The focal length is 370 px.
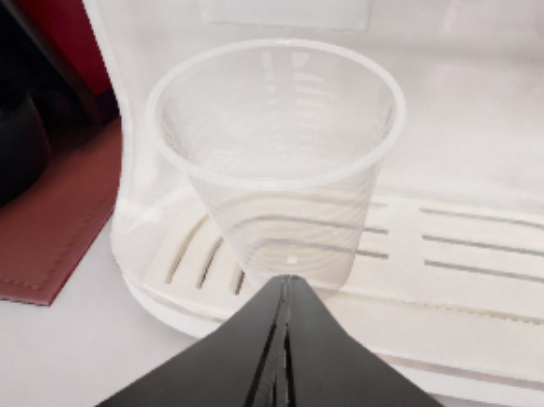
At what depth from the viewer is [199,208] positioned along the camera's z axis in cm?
18.0

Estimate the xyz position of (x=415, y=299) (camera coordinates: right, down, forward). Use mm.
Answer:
(57, 35, 146)

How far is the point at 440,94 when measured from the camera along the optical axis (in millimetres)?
159

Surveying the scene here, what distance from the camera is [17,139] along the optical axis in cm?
21.9

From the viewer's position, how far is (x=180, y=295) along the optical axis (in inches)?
5.98

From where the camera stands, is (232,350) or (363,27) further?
(363,27)

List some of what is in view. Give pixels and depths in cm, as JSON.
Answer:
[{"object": "clear plastic cup", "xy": [236, 126], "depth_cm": 13.6}, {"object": "white water dispenser", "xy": [412, 232], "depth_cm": 16.5}]

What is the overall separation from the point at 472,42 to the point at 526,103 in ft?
0.14

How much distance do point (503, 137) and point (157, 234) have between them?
16.9 cm

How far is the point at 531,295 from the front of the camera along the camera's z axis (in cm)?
14.3

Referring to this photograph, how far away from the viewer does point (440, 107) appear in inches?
6.46

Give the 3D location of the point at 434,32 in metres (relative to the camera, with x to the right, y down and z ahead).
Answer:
(0.064, -0.068, 0.134)

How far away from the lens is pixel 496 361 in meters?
0.13

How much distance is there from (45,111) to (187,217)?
6.67 inches

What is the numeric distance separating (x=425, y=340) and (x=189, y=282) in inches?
3.57

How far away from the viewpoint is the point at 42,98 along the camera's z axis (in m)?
0.26
